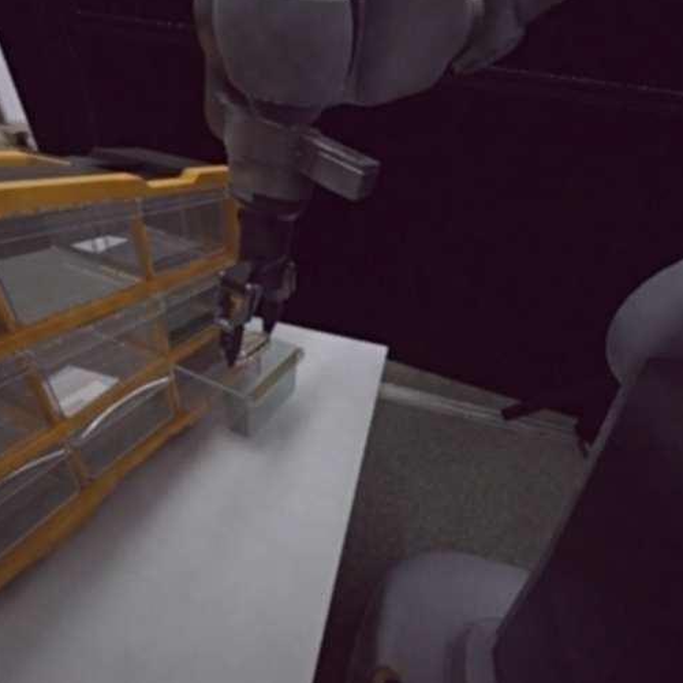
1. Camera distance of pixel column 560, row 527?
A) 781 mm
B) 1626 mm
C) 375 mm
C
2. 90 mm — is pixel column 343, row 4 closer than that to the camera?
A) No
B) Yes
A
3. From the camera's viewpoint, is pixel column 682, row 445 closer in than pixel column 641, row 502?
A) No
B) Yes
B
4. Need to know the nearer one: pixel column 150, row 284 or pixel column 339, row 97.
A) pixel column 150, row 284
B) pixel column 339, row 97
B
